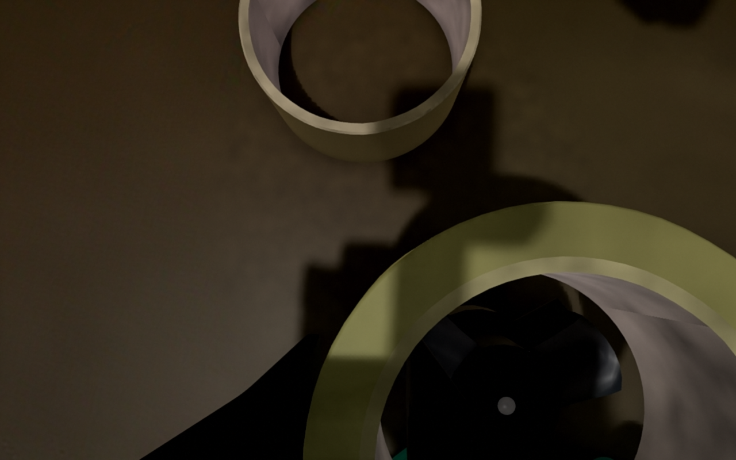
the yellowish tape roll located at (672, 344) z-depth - 11.2 cm
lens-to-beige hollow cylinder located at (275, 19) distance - 19.8 cm
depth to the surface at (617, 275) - 9.2 cm
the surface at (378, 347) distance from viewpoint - 9.3 cm
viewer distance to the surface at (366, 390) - 9.3 cm
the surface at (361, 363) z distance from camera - 9.3 cm
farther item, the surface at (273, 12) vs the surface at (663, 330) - the surface at (273, 12)
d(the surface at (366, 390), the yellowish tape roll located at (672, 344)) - 7.3 cm
